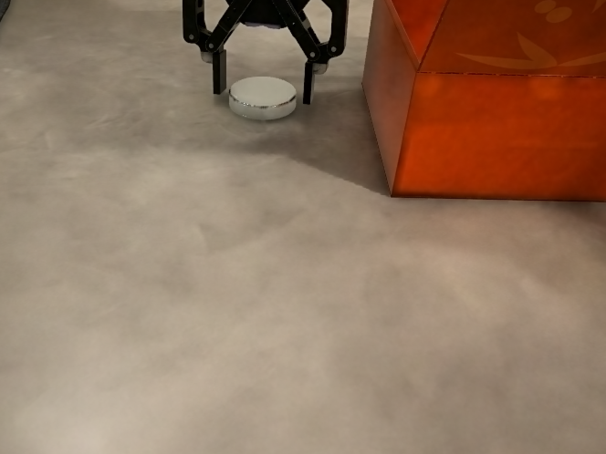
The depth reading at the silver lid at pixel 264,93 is 19.4 inches.
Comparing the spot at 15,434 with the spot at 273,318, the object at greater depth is the spot at 273,318.
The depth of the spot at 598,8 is 11.3 inches.
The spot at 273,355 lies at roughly 11.4 inches from the camera.
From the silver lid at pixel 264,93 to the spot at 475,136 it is 8.1 inches.
